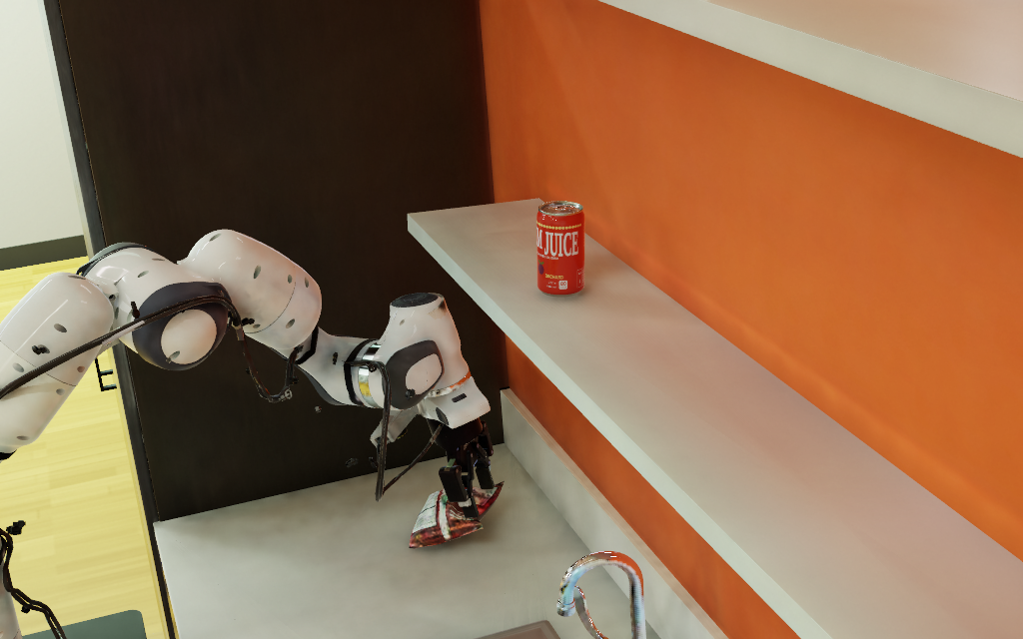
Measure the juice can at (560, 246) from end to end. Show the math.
Physical span ≈ 11.6 cm
Edges: (560, 200), (560, 297)
Span in pixels = 297 − 200 = 97 px
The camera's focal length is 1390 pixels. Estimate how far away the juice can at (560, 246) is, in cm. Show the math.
Distance from the camera = focal length × physical span / span in pixels = 1390 × 11.6 / 97 = 166.2 cm
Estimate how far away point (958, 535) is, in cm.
113.3
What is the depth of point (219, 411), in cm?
221.1
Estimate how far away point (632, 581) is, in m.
1.634
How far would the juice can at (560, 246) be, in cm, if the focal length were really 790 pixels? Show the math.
Distance from the camera = focal length × physical span / span in pixels = 790 × 11.6 / 97 = 94.5 cm
